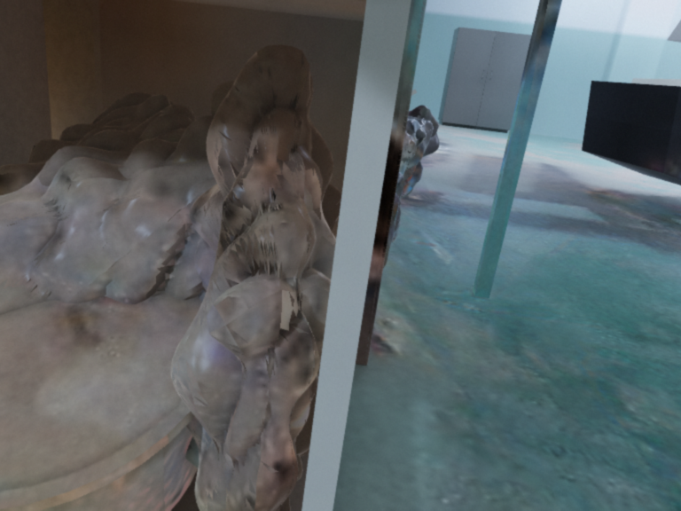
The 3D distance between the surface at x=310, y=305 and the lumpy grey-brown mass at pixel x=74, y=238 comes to 28 centimetres.
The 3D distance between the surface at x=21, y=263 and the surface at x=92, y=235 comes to 8 centimetres.
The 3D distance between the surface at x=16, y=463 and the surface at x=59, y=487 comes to 5 centimetres.
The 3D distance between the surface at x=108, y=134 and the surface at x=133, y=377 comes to 31 centimetres.
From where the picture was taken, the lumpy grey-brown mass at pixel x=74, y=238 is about 51 centimetres away.
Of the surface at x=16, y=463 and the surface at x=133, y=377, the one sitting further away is the surface at x=133, y=377.
